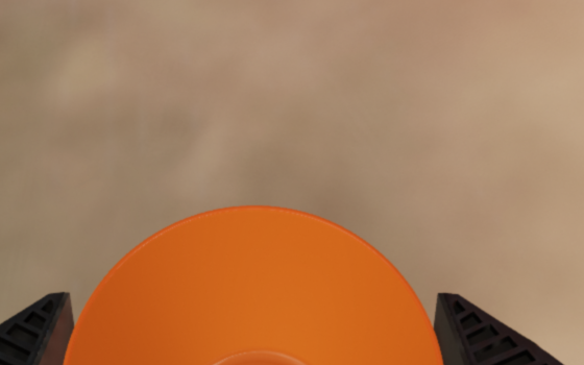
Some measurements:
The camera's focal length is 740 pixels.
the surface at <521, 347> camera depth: 146 millimeters
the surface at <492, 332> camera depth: 152 millimeters
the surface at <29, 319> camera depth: 152 millimeters
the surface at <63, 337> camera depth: 155 millimeters
